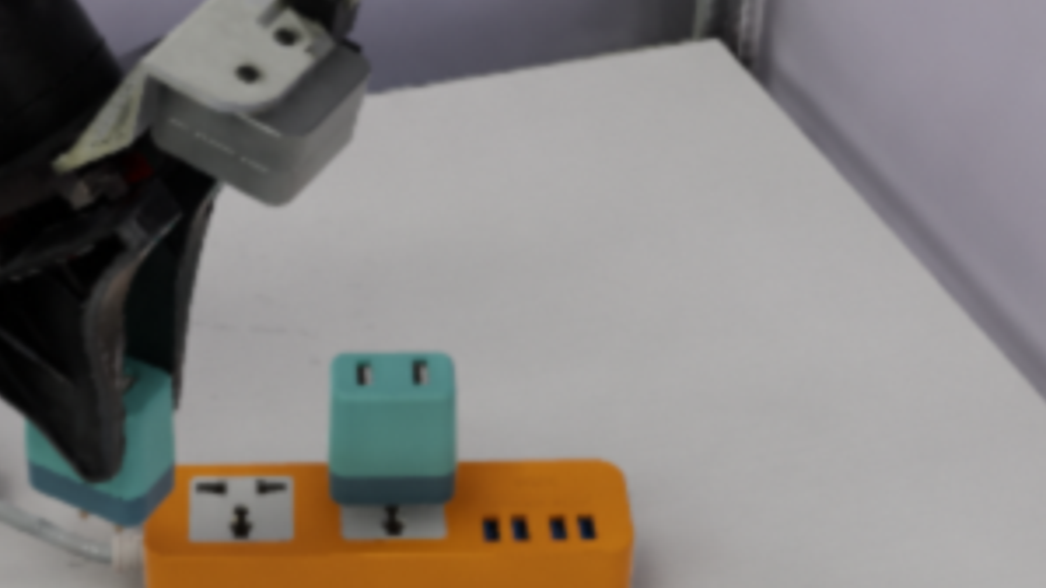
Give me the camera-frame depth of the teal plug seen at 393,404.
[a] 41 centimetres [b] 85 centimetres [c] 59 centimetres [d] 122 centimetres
[b]
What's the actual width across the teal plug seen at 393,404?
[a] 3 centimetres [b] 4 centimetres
[b]
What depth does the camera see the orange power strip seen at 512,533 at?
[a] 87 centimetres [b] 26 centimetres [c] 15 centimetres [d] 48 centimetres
[a]
